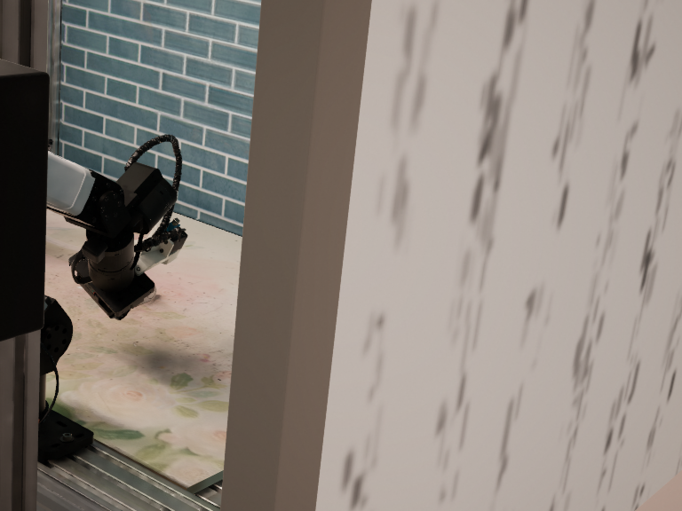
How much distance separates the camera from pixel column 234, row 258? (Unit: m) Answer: About 2.02 m.
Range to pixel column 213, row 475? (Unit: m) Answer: About 1.33 m.
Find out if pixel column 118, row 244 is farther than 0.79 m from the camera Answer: Yes.
